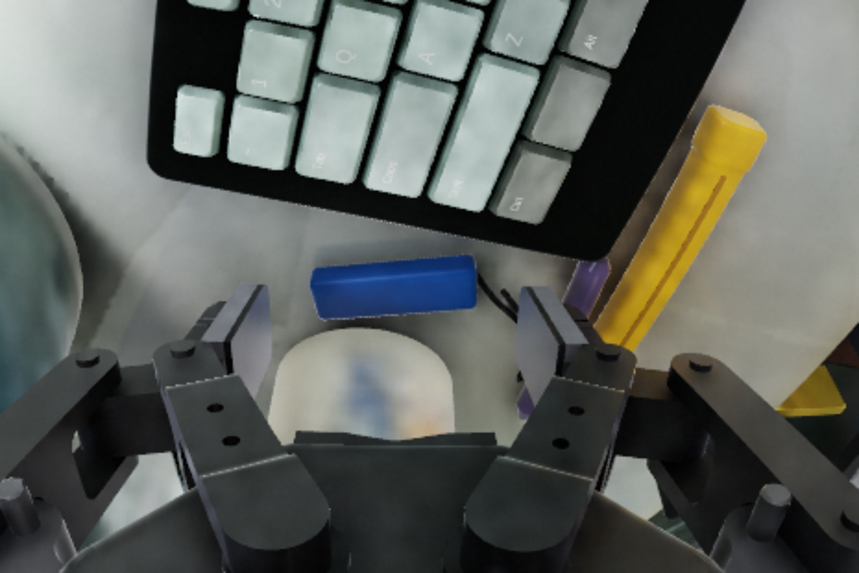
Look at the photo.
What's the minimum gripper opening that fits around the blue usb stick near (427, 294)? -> 1.7 cm
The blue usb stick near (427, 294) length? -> 4.8 cm
